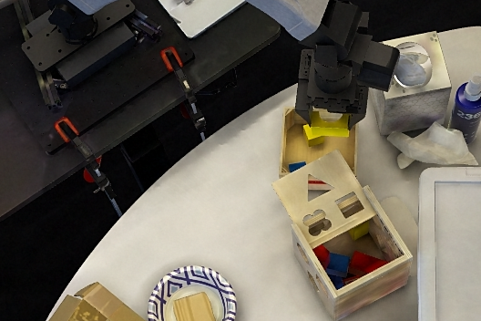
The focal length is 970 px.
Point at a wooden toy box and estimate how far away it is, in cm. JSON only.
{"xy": [332, 222], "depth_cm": 154.2}
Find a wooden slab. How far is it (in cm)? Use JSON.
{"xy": [191, 312], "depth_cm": 164.6}
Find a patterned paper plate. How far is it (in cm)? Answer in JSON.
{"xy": [191, 279], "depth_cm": 166.0}
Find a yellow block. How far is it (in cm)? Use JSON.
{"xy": [342, 126], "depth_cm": 157.2}
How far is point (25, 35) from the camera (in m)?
1.68
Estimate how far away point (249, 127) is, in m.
1.76
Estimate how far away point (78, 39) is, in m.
1.64
